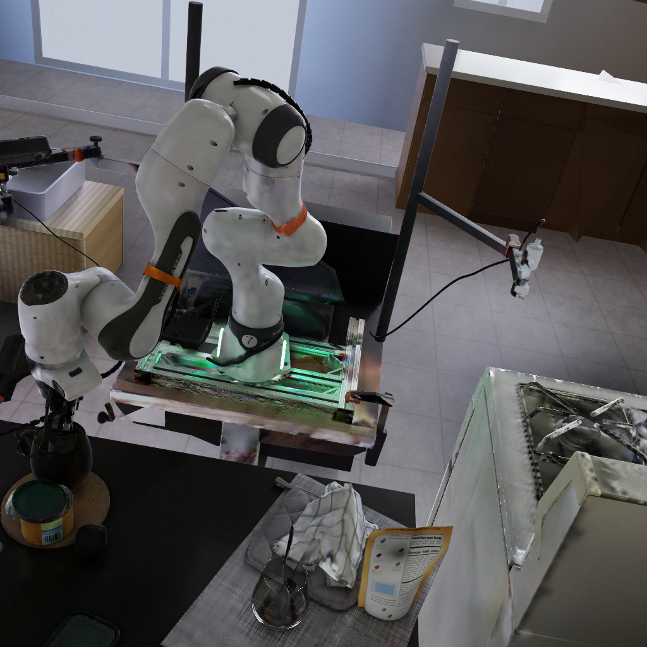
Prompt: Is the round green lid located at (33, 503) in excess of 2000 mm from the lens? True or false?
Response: false

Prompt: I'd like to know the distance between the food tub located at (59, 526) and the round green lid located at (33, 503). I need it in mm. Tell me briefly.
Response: 59 mm or so.

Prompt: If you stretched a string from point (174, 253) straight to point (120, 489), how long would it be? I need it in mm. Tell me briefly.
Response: 514 mm

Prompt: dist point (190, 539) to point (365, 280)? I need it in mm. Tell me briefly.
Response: Close to 975 mm.

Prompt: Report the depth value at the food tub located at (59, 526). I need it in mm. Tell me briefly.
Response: It's 1173 mm away.

